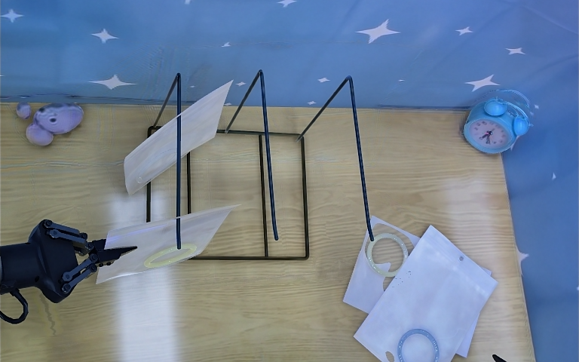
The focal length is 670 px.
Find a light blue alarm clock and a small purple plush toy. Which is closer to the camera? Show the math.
Light blue alarm clock: pixel (492, 118), depth ≈ 116.9 cm
Small purple plush toy: pixel (42, 128), depth ≈ 100.3 cm
Comparison: 100.3 < 116.9
Answer: small purple plush toy
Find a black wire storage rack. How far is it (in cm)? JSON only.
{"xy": [272, 258], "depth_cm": 107.0}
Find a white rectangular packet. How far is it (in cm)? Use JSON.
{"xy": [200, 225], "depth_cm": 84.9}
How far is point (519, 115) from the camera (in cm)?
117.5
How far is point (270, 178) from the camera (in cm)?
81.0
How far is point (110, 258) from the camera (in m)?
0.79
